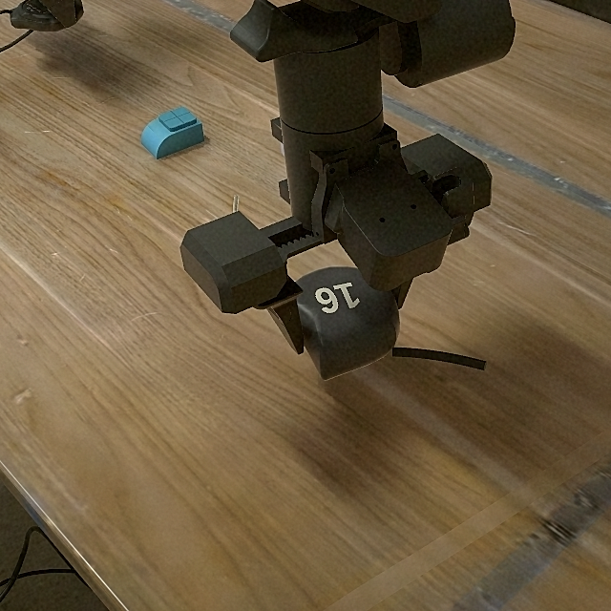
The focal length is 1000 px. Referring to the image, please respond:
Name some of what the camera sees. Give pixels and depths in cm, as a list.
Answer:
- blue toy building block (178, 134): 87.2 cm

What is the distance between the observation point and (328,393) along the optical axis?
0.66 metres

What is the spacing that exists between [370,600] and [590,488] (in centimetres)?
15.1

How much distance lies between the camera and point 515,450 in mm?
617

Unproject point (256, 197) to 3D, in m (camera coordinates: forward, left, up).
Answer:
(0.826, 0.041, 0.090)

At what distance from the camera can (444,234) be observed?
1.714 feet

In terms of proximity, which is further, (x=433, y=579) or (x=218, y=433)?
(x=218, y=433)

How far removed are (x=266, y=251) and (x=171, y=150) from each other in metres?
0.36

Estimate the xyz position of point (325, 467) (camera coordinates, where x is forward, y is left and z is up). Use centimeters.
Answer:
(61.5, -1.2, -10.0)

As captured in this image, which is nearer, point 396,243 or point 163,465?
point 396,243

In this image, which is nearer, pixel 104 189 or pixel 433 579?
pixel 433 579

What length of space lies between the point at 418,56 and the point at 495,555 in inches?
10.95

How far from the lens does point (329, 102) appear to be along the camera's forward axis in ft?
1.69

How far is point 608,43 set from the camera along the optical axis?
0.98 meters

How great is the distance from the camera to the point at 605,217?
0.78 metres

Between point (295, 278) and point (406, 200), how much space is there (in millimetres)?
226

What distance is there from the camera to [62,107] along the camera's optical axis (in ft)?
3.11

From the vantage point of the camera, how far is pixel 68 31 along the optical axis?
3.494ft
